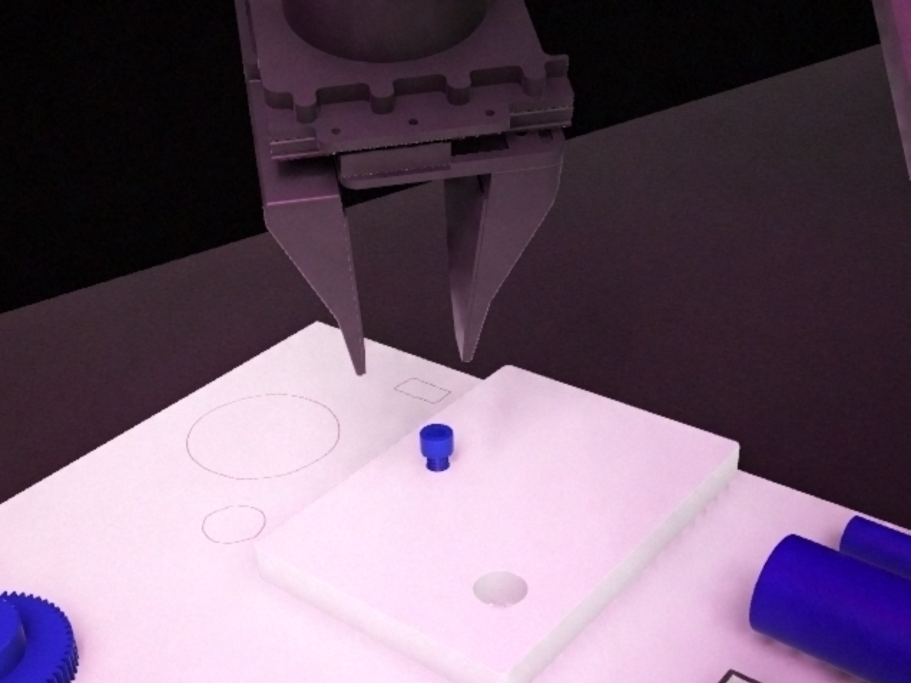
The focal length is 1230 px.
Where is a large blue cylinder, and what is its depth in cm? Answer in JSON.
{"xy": [794, 579], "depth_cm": 36.2}
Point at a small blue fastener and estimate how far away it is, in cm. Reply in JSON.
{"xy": [431, 437], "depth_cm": 44.3}
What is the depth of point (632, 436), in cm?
46.0
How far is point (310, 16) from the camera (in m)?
0.32
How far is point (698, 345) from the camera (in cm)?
55.4
